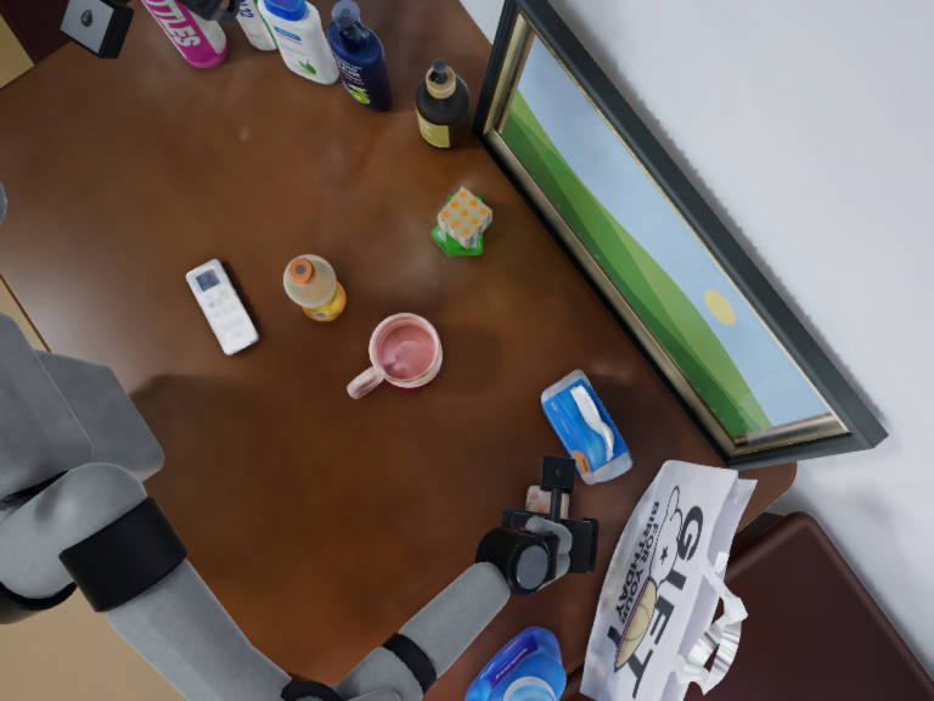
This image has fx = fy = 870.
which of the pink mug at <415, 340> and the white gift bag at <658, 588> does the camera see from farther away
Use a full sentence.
Of the pink mug at <415, 340> and the white gift bag at <658, 588>, the camera is farther from the pink mug.
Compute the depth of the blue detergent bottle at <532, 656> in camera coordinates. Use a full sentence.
Along the camera's viewing axis, the blue detergent bottle at <532, 656> is 42 in out.
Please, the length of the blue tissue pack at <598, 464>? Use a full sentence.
The estimate for the length of the blue tissue pack at <598, 464> is 6 in.
